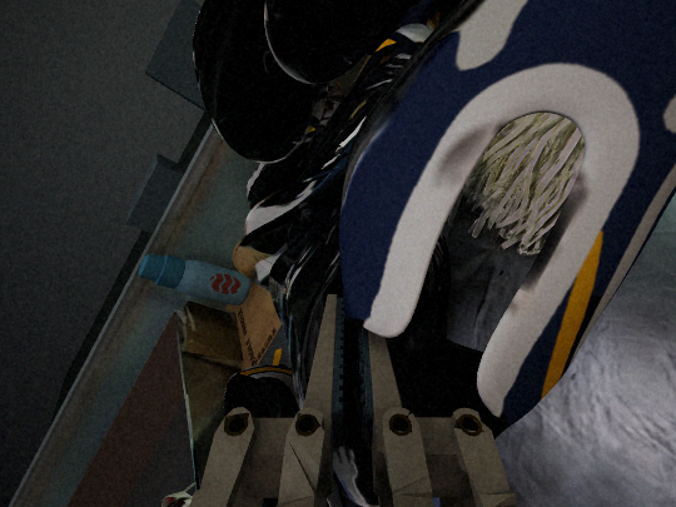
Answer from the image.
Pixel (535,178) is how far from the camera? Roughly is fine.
Approx. 29 cm
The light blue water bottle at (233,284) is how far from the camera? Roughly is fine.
Approx. 66 cm
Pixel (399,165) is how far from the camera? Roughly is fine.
Approx. 12 cm
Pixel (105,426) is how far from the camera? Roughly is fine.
Approx. 74 cm
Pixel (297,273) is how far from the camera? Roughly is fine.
Approx. 29 cm
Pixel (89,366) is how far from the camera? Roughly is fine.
Approx. 66 cm
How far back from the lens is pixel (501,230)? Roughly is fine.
Approx. 30 cm
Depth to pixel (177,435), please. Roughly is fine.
Approx. 71 cm
